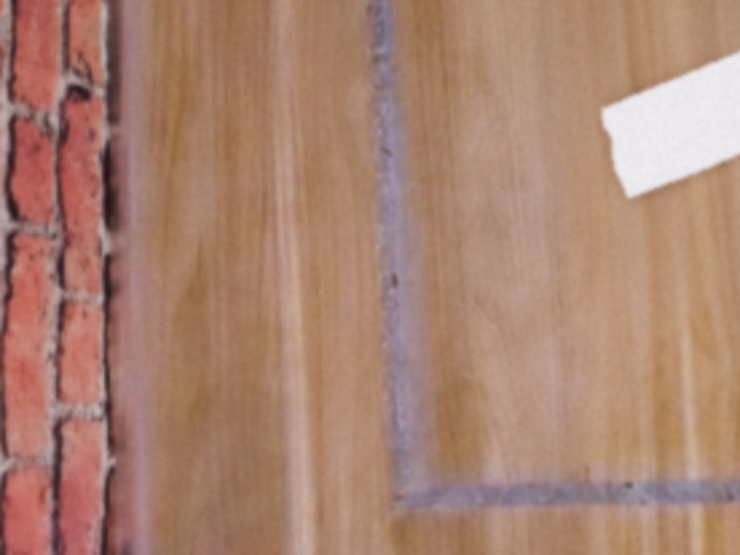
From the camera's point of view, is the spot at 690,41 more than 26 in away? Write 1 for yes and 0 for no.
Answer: 1
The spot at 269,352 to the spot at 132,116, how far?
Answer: approx. 10.3 in
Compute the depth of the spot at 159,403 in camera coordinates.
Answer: approx. 48.0 in
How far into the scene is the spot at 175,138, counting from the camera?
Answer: approx. 48.2 in
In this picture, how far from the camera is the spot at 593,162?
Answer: approx. 42.0 in
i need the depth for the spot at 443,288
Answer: approx. 43.9 in
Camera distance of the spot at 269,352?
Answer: approx. 46.3 in
